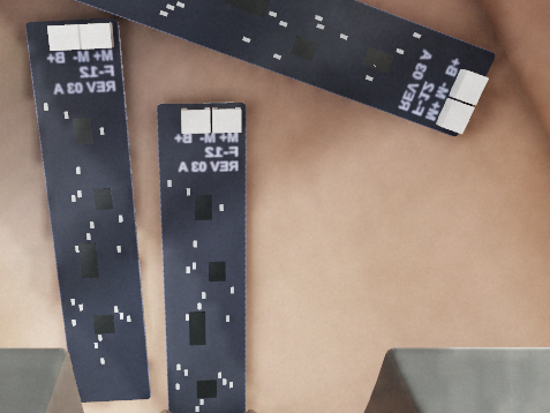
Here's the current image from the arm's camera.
Of the point at (236,64) and the point at (292,315), the camera is closer to the point at (236,64).
In this image, the depth of the dark circuit board at (194,165) is roughly 133 mm.
The depth of the point at (258,113) is 134 mm.
Between the point at (136,94) and the point at (374,368), the one more in the foreground is the point at (136,94).
The point at (352,292) is more remote from the camera than the point at (240,22) by 25 mm.
The distance separating the point at (352,292) and the dark circuit board at (194,165) is roughly 51 mm.
